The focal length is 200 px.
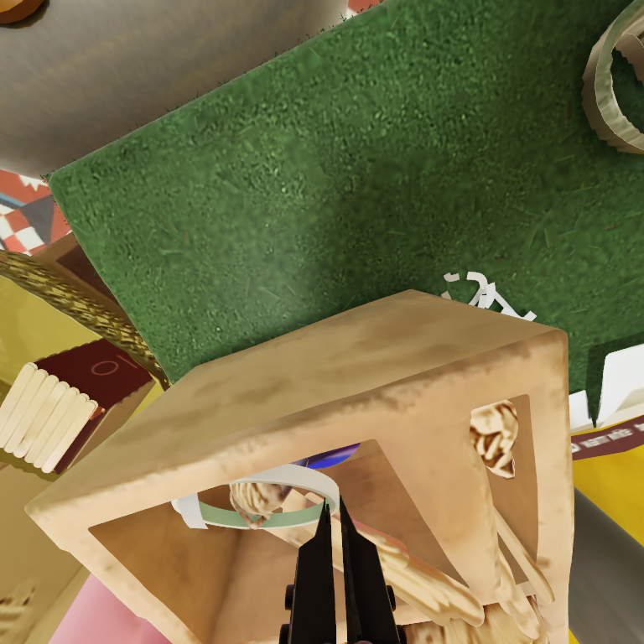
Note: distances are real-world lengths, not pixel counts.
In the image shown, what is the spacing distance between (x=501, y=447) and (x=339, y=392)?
5.8 centimetres

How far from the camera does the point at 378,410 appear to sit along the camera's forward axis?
2.52 inches

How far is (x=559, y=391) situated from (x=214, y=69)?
0.303 metres

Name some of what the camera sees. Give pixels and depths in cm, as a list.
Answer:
- brown handled scissors (595, 71): 12.1 cm

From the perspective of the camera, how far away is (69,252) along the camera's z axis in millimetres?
227

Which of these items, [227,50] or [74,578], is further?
[74,578]

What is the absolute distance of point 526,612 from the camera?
0.280ft

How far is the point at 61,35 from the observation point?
0.135 metres

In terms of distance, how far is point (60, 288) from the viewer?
209 mm

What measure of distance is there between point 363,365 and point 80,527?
0.123 m

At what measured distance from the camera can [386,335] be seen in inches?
3.86

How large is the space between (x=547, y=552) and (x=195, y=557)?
0.168 metres

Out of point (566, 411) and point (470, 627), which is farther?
point (470, 627)

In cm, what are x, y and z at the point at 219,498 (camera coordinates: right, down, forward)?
(-7.0, 12.0, 14.0)

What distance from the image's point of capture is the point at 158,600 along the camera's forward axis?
0.092 metres

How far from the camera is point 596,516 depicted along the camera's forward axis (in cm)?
11.9

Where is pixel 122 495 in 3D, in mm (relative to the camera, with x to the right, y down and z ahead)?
(-69, 60, 71)

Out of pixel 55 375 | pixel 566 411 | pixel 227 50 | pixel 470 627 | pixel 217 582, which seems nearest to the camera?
pixel 566 411
